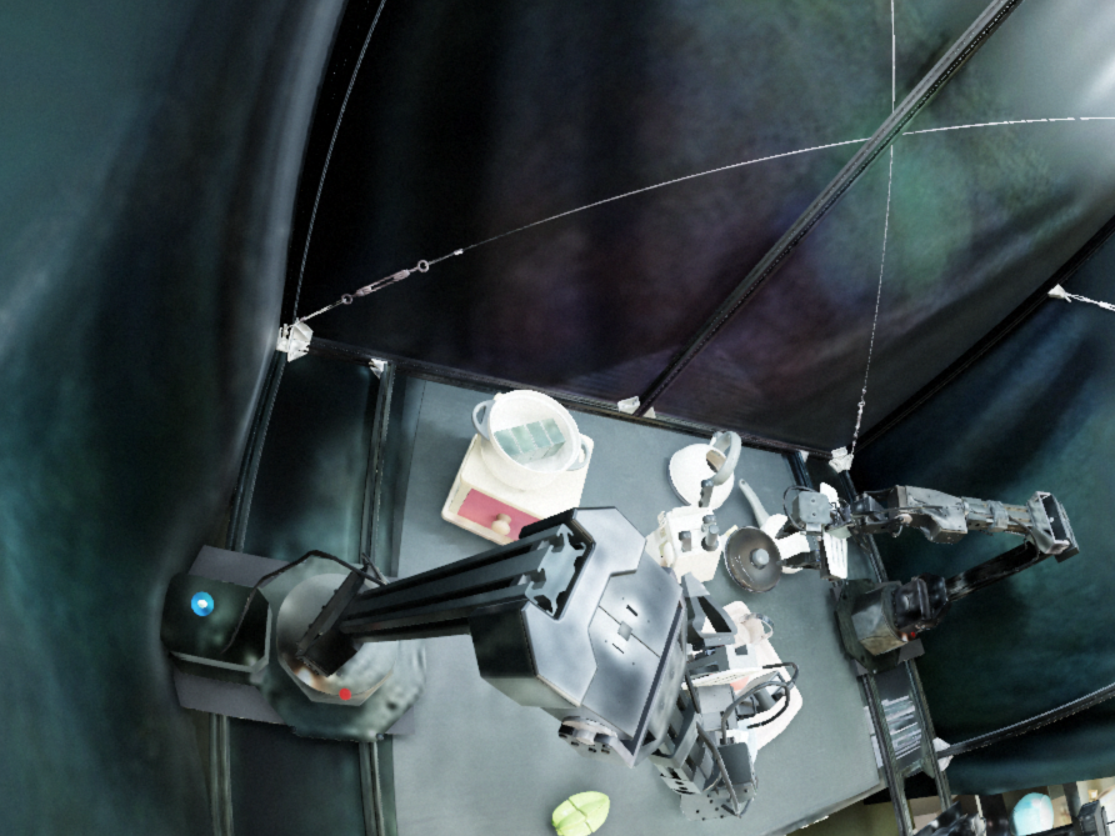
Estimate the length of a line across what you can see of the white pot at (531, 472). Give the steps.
Actual size ≈ 12.0 cm
Opposite edges: (506, 393), (550, 483)
Size in pixels = √((550 − 506)² + (483 − 393)²) = 100 px
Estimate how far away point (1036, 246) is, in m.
0.770
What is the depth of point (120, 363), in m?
0.251
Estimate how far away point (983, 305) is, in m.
0.888
